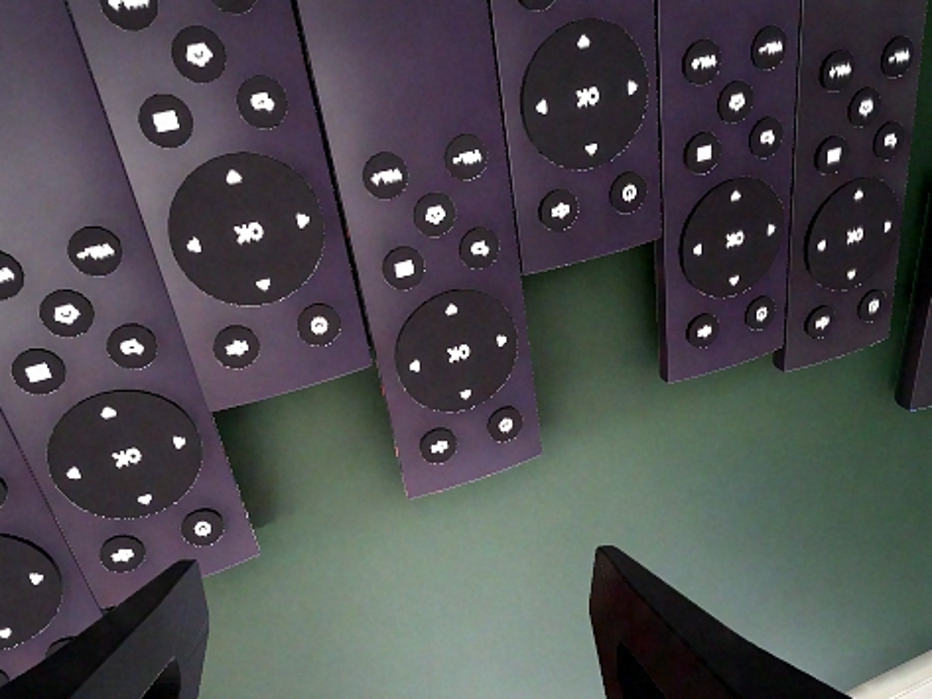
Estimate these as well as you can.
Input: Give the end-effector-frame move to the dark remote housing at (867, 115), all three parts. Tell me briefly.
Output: It needs 5.3 inches right, 2.3 inches up and 4.7 inches forward.
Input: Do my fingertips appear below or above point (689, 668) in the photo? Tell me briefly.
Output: In the photo, the fingertips are above point (689, 668).
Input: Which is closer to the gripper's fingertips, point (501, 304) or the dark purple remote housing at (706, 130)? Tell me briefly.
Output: My pick is point (501, 304).
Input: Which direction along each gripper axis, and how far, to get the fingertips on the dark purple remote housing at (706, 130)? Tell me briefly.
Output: It's 3.2 inches right, 2.2 inches up and 4.2 inches forward.
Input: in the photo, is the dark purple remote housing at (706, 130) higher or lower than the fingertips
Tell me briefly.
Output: In the photo, the dark purple remote housing at (706, 130) appears higher than the fingertips.
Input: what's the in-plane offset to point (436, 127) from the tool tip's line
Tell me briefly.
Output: That's 0.4 inches right and 2.3 inches up.
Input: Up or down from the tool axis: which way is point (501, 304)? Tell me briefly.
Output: Move up.
